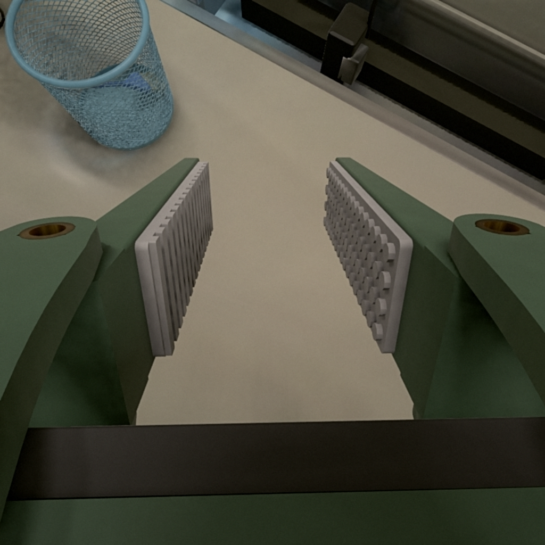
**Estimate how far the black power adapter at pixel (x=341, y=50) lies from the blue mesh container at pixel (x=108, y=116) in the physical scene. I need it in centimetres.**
22.8 centimetres

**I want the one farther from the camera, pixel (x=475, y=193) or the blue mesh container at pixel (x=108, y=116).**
pixel (x=475, y=193)

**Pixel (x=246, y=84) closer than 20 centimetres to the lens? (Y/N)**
N

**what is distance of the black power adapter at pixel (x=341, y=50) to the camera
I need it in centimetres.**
36.7 centimetres

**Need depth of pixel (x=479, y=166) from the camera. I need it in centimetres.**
33.5 centimetres

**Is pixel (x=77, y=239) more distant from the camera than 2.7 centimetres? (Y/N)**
Y

